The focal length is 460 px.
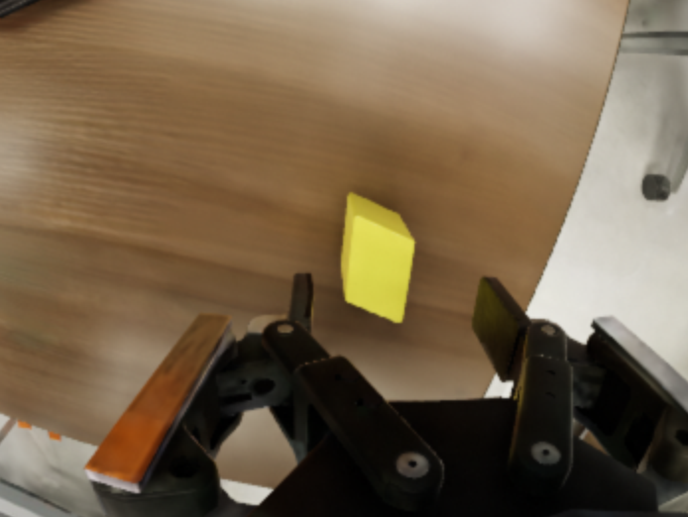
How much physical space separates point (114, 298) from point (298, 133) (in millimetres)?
138

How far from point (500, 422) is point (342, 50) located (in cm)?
17.2

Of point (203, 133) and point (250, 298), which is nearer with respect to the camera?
point (203, 133)

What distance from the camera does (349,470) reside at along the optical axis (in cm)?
7.8

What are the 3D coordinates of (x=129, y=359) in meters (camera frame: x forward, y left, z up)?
(0.253, 0.129, -0.060)

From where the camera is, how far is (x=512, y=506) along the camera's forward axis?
6.9 cm

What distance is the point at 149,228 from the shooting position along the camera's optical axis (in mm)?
224

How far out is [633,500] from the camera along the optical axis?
0.068m

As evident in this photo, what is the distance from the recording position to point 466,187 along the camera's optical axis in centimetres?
22.5

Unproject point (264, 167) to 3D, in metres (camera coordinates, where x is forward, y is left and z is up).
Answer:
(0.216, 0.038, 0.044)

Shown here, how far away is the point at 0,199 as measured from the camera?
0.210m

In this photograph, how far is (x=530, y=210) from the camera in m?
0.231

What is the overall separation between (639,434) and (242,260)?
193 millimetres

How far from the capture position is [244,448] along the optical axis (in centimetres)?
28.3

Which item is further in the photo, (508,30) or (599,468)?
(508,30)

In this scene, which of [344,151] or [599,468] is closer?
[599,468]

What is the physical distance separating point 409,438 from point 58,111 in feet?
0.740
